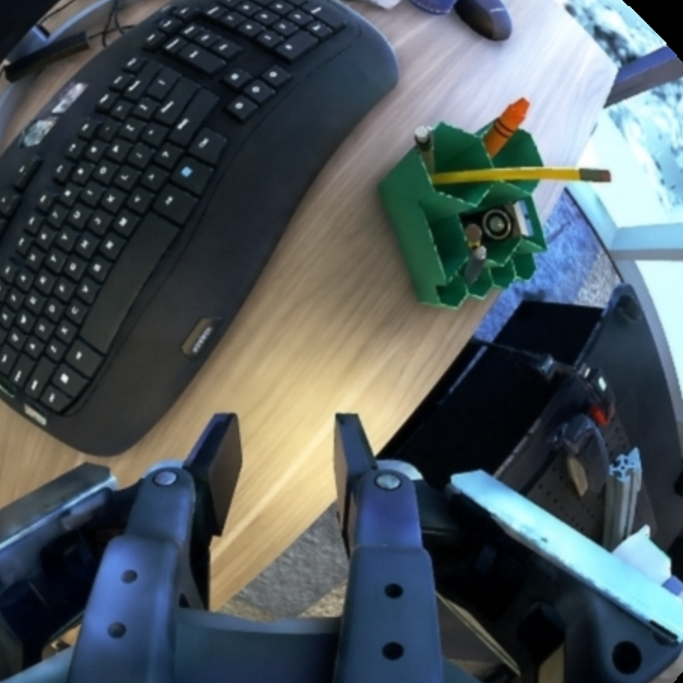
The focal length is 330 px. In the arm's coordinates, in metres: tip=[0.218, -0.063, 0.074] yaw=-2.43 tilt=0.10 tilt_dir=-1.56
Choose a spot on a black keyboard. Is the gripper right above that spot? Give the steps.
Black keyboard: pixel (238, 118)
Where the gripper would land: (285, 353)
Gap right in the image ≈ -0.033 m
Gap up in the image ≈ 0.180 m
Image right, in the arm's axes = (cos(yaw), sin(yaw)) = (cos(-2.43), sin(-2.43)) = (-0.757, -0.653)
Image up, in the arm's axes = (-sin(yaw), cos(yaw)) = (0.653, -0.757)
Move = gap right × image right + gap up × image up = -0.033 × (-0.757, -0.653) + 0.180 × (0.653, -0.757) = (0.143, -0.115) m
New position = tip + move = (0.218, -0.063) + (0.143, -0.115) = (0.361, -0.178) m
Length of the move = √(0.143² + (-0.115)²) = 0.184 m
Lined up (within 0.02 m)? 0.184 ≥ 0.02, so no
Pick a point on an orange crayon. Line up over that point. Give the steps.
Orange crayon: pixel (507, 127)
Where the gripper would land: (285, 353)
Gap right in the image ≈ 0.144 m
Gap up in the image ≈ 0.167 m
Image right, in the arm's axes = (cos(yaw), sin(yaw)) = (cos(-2.43), sin(-2.43)) = (-0.757, -0.653)
Image up, in the arm's axes = (-sin(yaw), cos(yaw)) = (0.653, -0.757)
Move = gap right × image right + gap up × image up = 0.144 × (-0.757, -0.653) + 0.167 × (0.653, -0.757) = (0.000, -0.220) m
New position = tip + move = (0.218, -0.063) + (0.000, -0.220) = (0.218, -0.283) m
Length of the move = √(0.000² + (-0.220)²) = 0.220 m
Lined up already (within 0.02 m)? 0.220 ≥ 0.02, so no
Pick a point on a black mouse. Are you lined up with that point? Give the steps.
Black mouse: pixel (485, 33)
Where the gripper would land: (285, 353)
Gap right in the image ≈ 0.216 m
Gap up in the image ≈ 0.362 m
Image right, in the arm's axes = (cos(yaw), sin(yaw)) = (cos(-2.43), sin(-2.43)) = (-0.757, -0.653)
Image up, in the arm's axes = (-sin(yaw), cos(yaw)) = (0.653, -0.757)
Move = gap right × image right + gap up × image up = 0.216 × (-0.757, -0.653) + 0.362 × (0.653, -0.757) = (0.073, -0.415) m
New position = tip + move = (0.218, -0.063) + (0.073, -0.415) = (0.291, -0.478) m
Length of the move = √(0.073² + (-0.415)²) = 0.421 m
Lined up (within 0.02 m)? 0.421 ≥ 0.02, so no
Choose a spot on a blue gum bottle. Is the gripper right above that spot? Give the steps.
Blue gum bottle: pixel (435, 11)
Where the gripper would land: (285, 353)
Gap right in the image ≈ 0.158 m
Gap up in the image ≈ 0.378 m
Image right, in the arm's axes = (cos(yaw), sin(yaw)) = (cos(-2.43), sin(-2.43)) = (-0.757, -0.653)
Image up, in the arm's axes = (-sin(yaw), cos(yaw)) = (0.653, -0.757)
Move = gap right × image right + gap up × image up = 0.158 × (-0.757, -0.653) + 0.378 × (0.653, -0.757) = (0.127, -0.389) m
New position = tip + move = (0.218, -0.063) + (0.127, -0.389) = (0.345, -0.452) m
Length of the move = √(0.127² + (-0.389)²) = 0.409 m
Lined up (within 0.02 m)? 0.409 ≥ 0.02, so no
